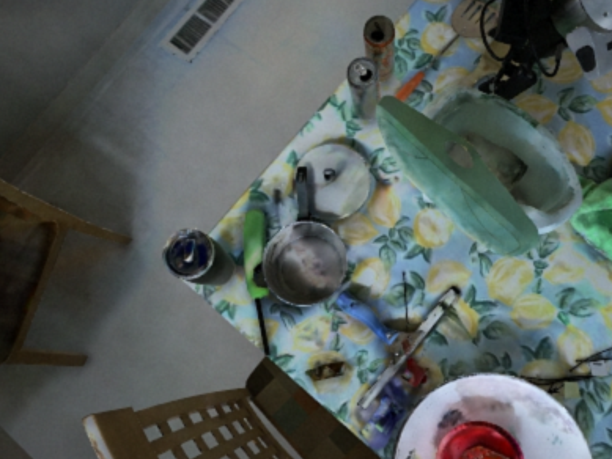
From where this photo was taken, how far away is the point at (x=136, y=181)?
1. 39.5in
2. 82.5in
2

Seen from the camera, which is farther off, the point at (x=401, y=157) or the point at (x=427, y=429)?
1. the point at (x=401, y=157)
2. the point at (x=427, y=429)
2

what depth is the saucepan near (x=309, y=255) at
1. 44.8in
2. 26.7in
3. 15.9in
1

Please compute the straight-line distance between the point at (x=175, y=162) and the saucepan near (x=309, y=255).
1. 20.4in
2. 9.7in
3. 42.8in
3

What depth does the camera see the point at (x=346, y=109) at?
1. 26.7in
2. 47.3in
2

